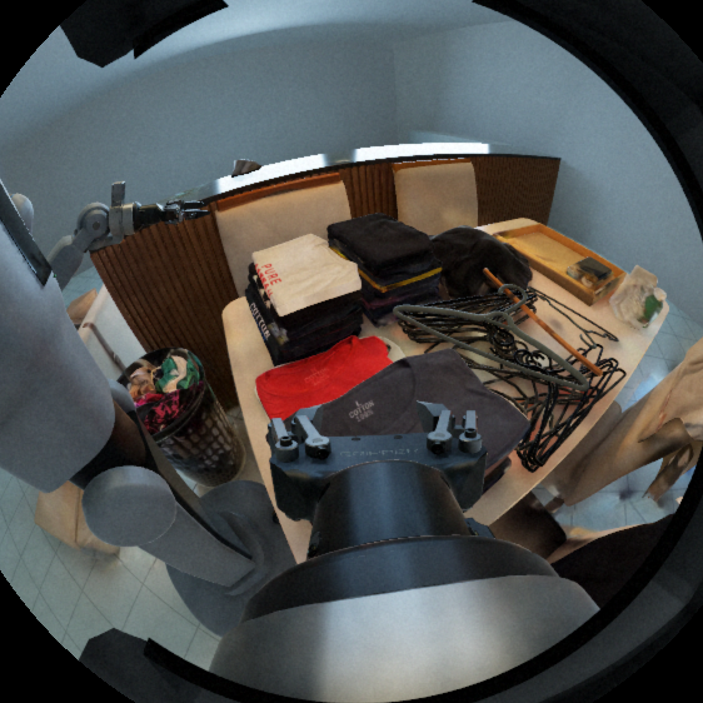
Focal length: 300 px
### What distance is there between the gray plastic hanger at (515,330) and point (280,497)?
550 millimetres

### Could you figure out which of point (319,444) and the gray plastic hanger at (515,330) is farther away?
the gray plastic hanger at (515,330)

### Which lies at the greater depth: point (179,453) or point (505,634)?
point (179,453)

### I'd like to know which is nearer the camera: point (90,409) or point (628,309).
point (90,409)

### Camera distance of point (280,497)?
113 millimetres

### How far does point (179,453) sit from point (505,634)?
1082 millimetres

### how far between point (252,499) and point (319,444)
970 millimetres

